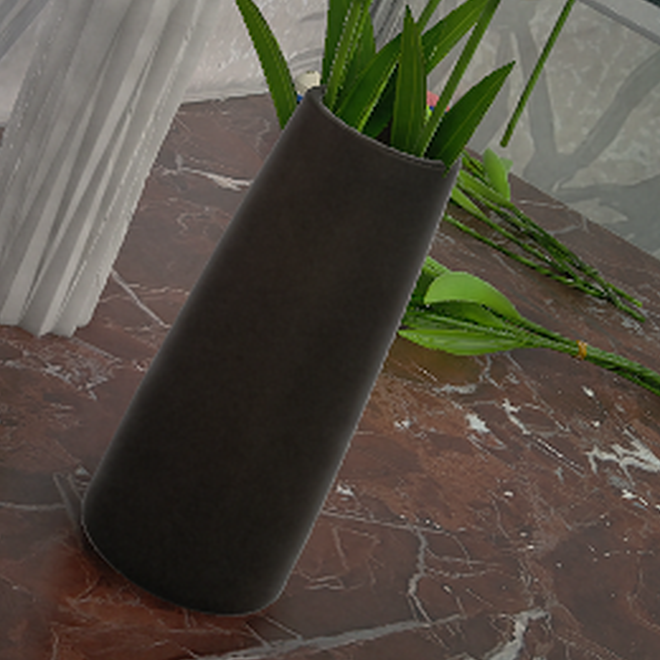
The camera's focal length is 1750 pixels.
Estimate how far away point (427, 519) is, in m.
0.904
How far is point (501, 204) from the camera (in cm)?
144.8
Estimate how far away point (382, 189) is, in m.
0.673
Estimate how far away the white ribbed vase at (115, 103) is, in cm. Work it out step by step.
True size ≈ 7.7 cm
Edges: (28, 68), (169, 125)
Size in pixels = √((169 − 28)² + (125 − 68)²) = 152 px
Distance from the camera = focal length × true size ÷ size in pixels = 1750 × 7.7 ÷ 152 = 88.7 cm
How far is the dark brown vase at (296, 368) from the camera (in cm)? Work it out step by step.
True size ≈ 8.6 cm
Edges: (180, 310), (366, 403)
Size in pixels = √((366 − 180)² + (403 − 310)²) = 208 px
Distance from the camera = focal length × true size ÷ size in pixels = 1750 × 8.6 ÷ 208 = 72.4 cm
